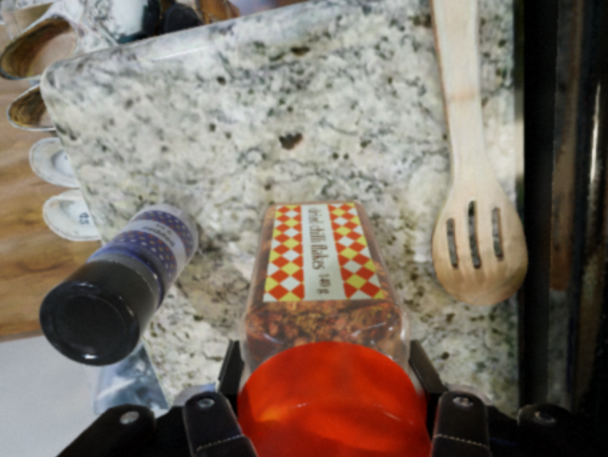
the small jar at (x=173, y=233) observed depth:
249mm
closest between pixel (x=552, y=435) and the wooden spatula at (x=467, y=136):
pixel (x=552, y=435)
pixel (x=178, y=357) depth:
325mm
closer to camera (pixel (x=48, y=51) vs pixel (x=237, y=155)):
pixel (x=237, y=155)
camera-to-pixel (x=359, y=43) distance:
247mm
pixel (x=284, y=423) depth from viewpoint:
106mm
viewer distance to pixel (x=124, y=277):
189mm
